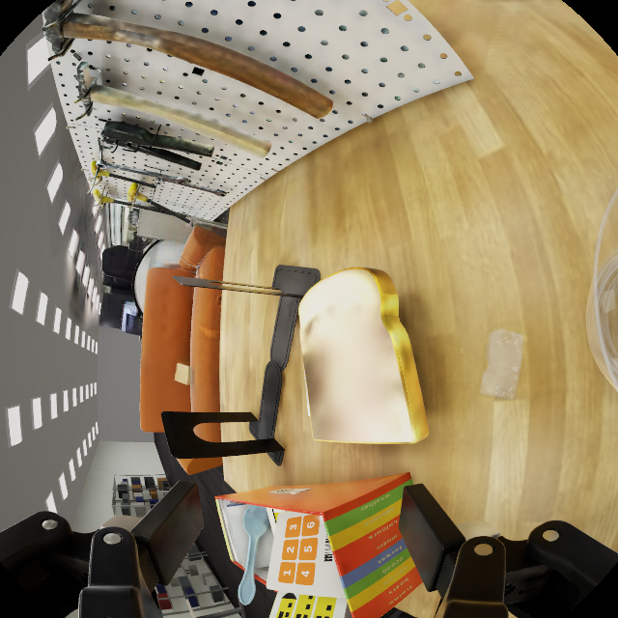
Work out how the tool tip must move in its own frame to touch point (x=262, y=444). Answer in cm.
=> Move 6.1 cm to the left, 8.3 cm down and 26.7 cm forward.
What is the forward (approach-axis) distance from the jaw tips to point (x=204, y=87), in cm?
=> Point (x=204, y=87): 10.8 cm.
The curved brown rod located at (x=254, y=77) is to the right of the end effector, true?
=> no
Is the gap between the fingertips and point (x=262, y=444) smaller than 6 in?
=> no
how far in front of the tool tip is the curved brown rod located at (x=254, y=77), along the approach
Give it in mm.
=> Close to 64 mm.
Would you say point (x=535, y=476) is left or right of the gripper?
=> Should be right.
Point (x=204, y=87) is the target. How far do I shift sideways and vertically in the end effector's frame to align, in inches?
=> The alignment correction needed for point (x=204, y=87) in the gripper frame is 4.8 in to the left and 13.8 in up.
